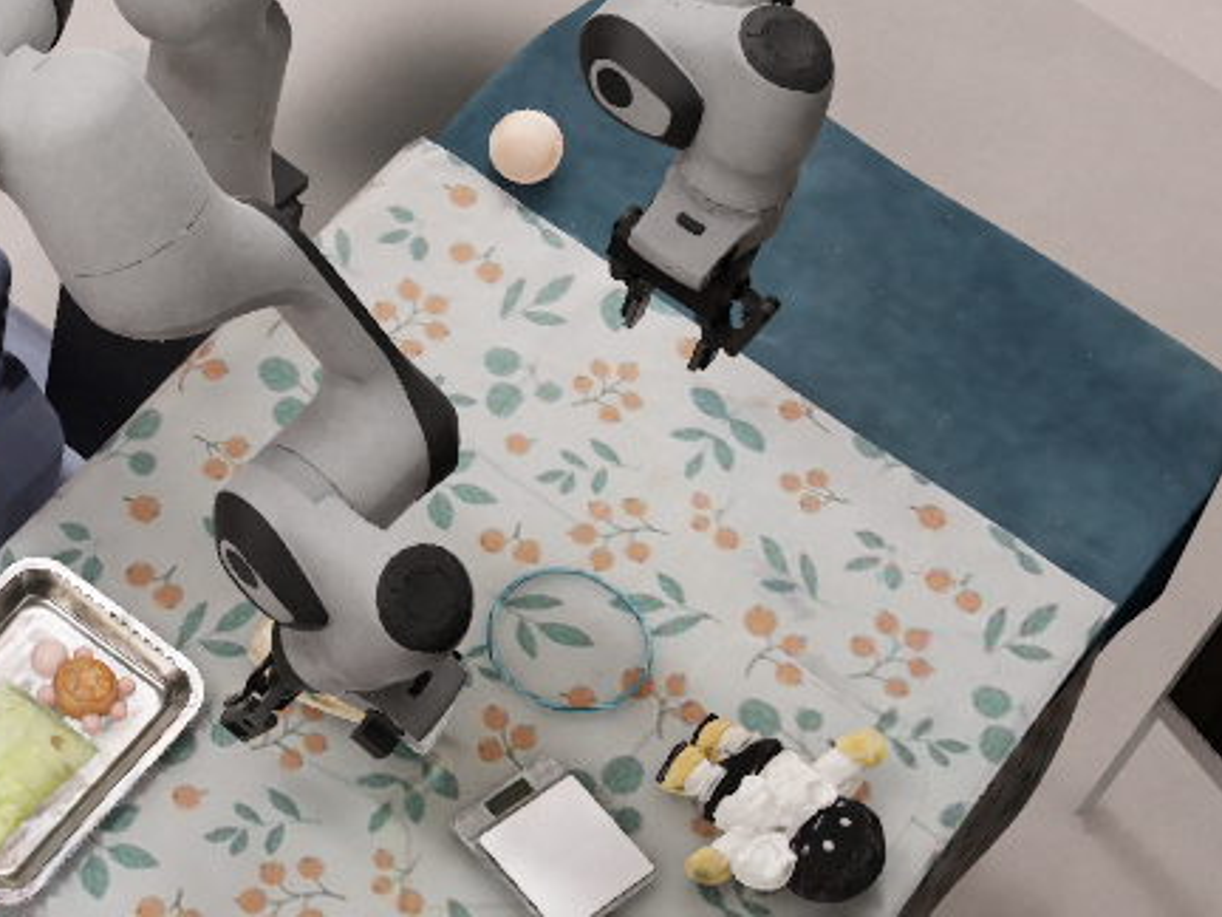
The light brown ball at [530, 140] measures 0.06 metres across.
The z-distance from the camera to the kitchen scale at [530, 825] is 2.44 metres.
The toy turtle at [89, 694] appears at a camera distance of 2.43 metres.
